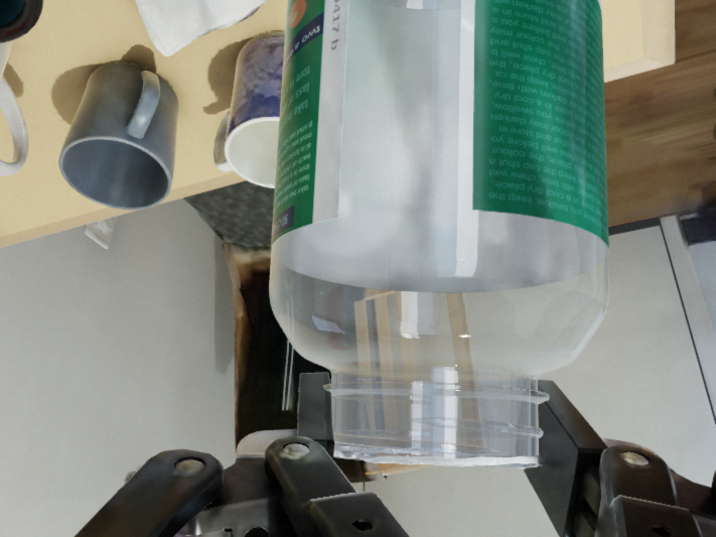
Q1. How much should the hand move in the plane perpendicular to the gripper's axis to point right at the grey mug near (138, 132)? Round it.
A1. left: 16 cm, up: 5 cm

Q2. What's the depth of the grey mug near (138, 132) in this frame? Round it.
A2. 53 cm

